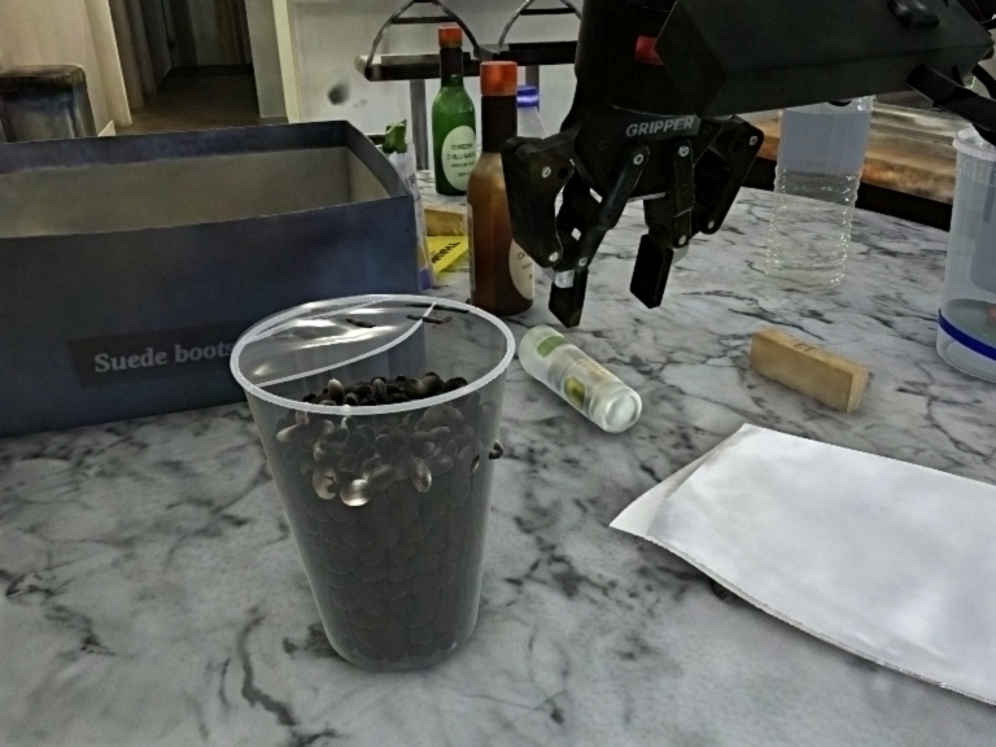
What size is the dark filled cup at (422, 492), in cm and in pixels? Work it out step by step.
True size ≈ 13.7 cm
Opposite edges: (351, 295), (472, 631)
Size in the image = √((472 − 351)² + (631 − 295)²) = 357 px
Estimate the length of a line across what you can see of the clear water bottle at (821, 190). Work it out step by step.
True size ≈ 6.1 cm
Opposite edges: (774, 184), (856, 195)
Size in the image = √((856 − 774)² + (195 − 184)²) = 83 px
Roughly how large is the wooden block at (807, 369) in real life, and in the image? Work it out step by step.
True size ≈ 7.6 cm
Opposite edges: (751, 346), (864, 393)
Size in the image = √((864 − 751)² + (393 − 346)²) = 122 px
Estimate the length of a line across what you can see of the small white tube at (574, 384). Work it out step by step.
True size ≈ 2.8 cm
Opposite edges: (564, 399), (593, 360)
Size in the image = √((593 − 564)² + (399 − 360)²) = 49 px
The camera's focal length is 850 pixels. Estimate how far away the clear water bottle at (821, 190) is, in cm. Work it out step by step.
Depth = focal length × true size / size in the image = 850 × 6.1 / 83 = 62.5 cm
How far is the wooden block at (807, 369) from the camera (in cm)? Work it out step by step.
Depth = focal length × true size / size in the image = 850 × 7.6 / 122 = 53.0 cm
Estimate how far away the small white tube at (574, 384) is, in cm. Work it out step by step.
Depth = focal length × true size / size in the image = 850 × 2.8 / 49 = 48.6 cm
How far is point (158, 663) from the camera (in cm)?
32.6
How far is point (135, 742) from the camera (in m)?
0.292
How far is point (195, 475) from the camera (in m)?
0.445
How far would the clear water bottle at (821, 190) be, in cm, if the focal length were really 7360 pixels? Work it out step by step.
Depth = focal length × true size / size in the image = 7360 × 6.1 / 83 = 540.9 cm
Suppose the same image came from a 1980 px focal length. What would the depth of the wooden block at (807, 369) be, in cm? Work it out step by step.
Depth = focal length × true size / size in the image = 1980 × 7.6 / 122 = 123.3 cm
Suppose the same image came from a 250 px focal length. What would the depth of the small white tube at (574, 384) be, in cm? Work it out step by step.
Depth = focal length × true size / size in the image = 250 × 2.8 / 49 = 14.3 cm
